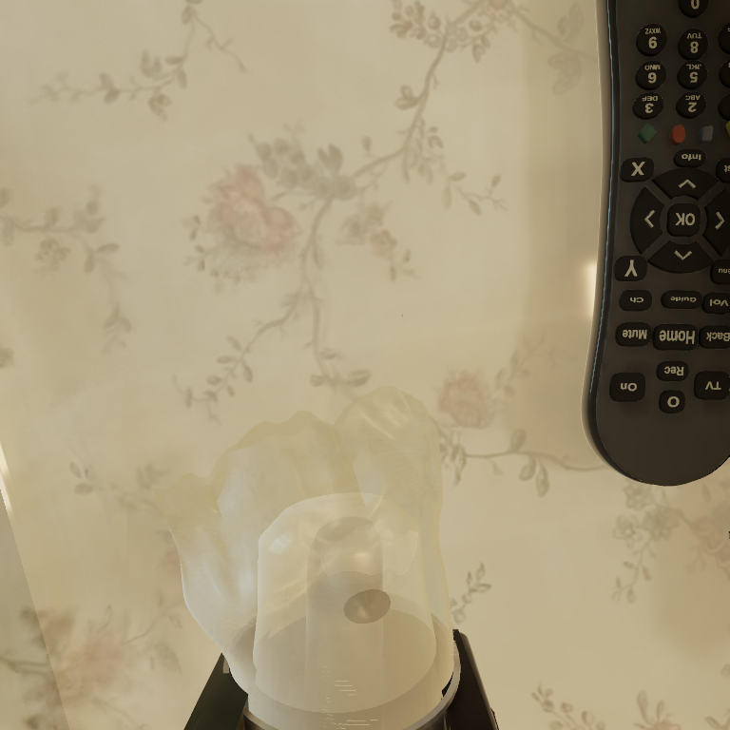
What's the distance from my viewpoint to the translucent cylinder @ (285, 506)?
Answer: approximately 3.1in
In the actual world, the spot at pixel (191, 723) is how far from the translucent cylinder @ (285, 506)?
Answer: approximately 1.2in
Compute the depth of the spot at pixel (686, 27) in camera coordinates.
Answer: approximately 6.8in
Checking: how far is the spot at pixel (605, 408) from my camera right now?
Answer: approximately 7.2in
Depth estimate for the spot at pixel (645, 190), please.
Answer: approximately 6.9in
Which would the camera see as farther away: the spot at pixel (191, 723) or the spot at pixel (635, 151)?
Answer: the spot at pixel (635, 151)
